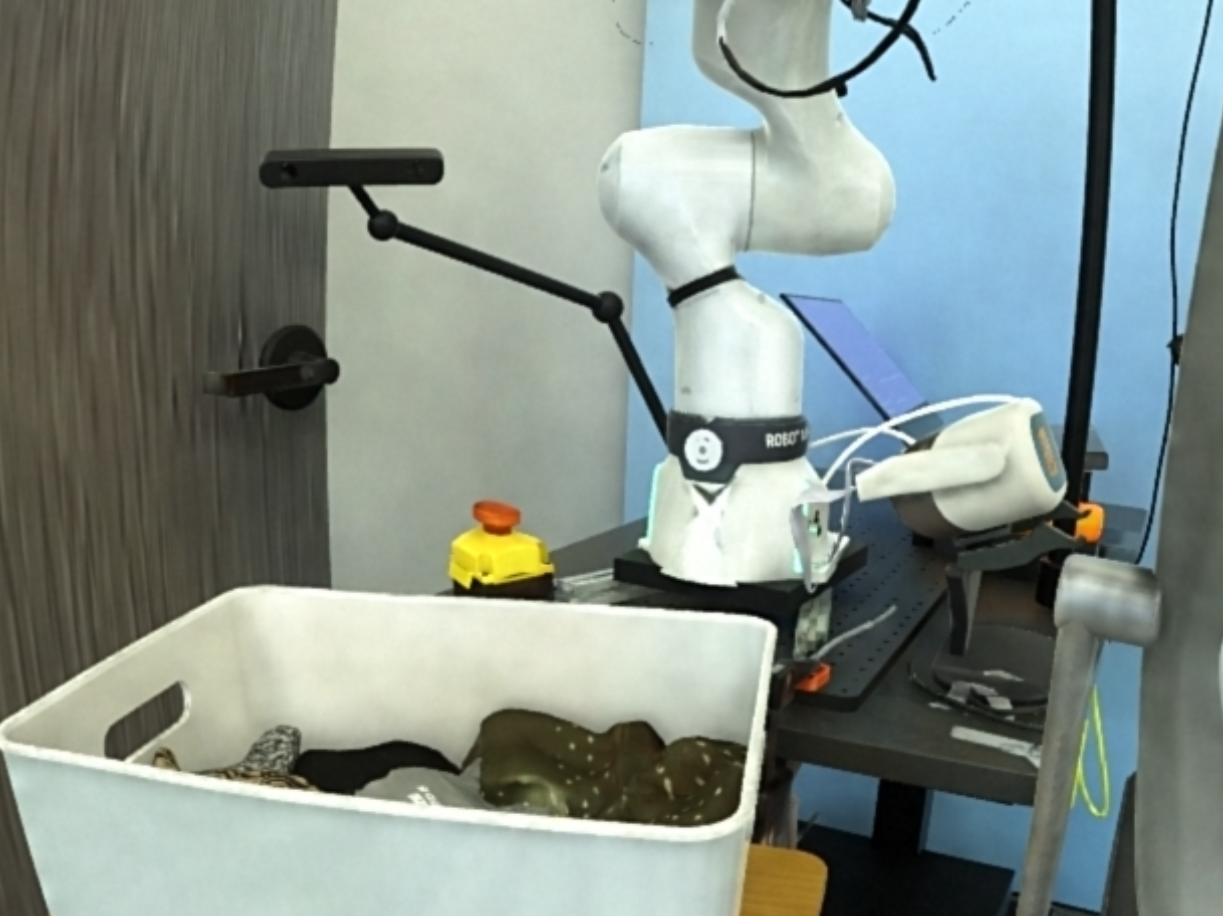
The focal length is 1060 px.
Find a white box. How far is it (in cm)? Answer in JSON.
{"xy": [450, 910], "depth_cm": 43.7}
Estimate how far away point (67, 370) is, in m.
0.835
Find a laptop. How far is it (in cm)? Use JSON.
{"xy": [882, 392], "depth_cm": 126.1}
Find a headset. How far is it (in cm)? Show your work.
Pixel: (987, 477)
Edges: (907, 446), (938, 538)
Size in pixels = sqrt((938 - 907)**2 + (538 - 446)**2) = 97 px
Physical size ~ 7.4 cm
Depth = focal length * physical size / size in pixels = 1060 * 7.4 / 97 = 80.9 cm
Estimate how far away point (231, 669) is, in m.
0.707
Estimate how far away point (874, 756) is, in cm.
71.8
